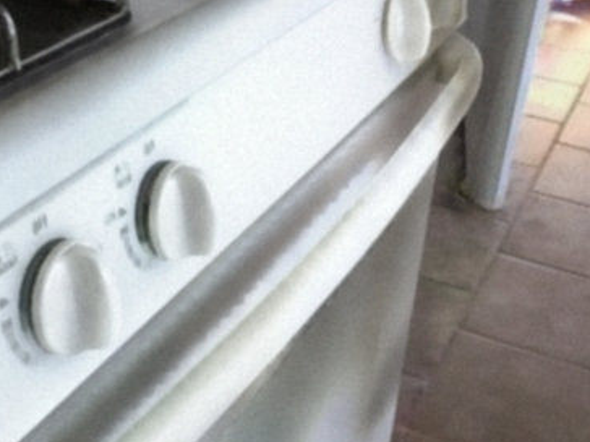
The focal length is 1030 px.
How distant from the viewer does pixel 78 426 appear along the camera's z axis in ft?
1.61

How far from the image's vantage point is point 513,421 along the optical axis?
1702 millimetres

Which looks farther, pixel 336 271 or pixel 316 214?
pixel 316 214

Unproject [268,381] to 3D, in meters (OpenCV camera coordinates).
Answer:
(-0.019, 0.115, 0.740)

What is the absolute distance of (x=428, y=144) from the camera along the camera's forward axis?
0.77 metres

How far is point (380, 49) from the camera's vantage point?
77.9 centimetres

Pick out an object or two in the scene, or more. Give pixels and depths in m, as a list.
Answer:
- grate (12, 57): 0.484 m
- burner knob (175, 195): 0.504 m

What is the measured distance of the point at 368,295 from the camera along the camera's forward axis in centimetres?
94.0

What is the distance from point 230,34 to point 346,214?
5.88 inches

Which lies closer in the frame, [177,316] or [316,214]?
[177,316]

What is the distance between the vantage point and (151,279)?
0.52 m

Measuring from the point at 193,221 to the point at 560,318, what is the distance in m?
1.57

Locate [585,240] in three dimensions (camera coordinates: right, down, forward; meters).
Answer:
(0.621, 0.041, 2.236)

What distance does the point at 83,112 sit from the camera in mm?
456

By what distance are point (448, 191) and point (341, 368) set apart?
1.50 meters

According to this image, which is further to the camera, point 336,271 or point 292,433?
point 292,433

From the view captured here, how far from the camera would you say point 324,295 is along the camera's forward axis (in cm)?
61.7

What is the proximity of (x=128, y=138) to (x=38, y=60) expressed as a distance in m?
0.06
